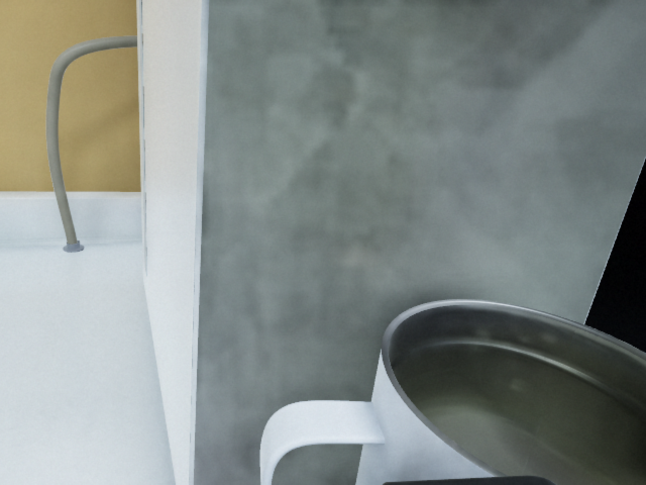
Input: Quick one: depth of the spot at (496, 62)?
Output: 13.9cm
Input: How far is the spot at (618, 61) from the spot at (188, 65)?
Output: 14.4cm
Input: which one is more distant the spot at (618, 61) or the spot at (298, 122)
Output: the spot at (618, 61)
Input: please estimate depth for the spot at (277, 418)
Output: 11.7cm
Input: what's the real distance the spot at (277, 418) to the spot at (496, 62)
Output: 12.1cm
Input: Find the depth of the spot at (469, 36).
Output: 13.2cm
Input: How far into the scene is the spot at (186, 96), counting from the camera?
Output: 12.5cm
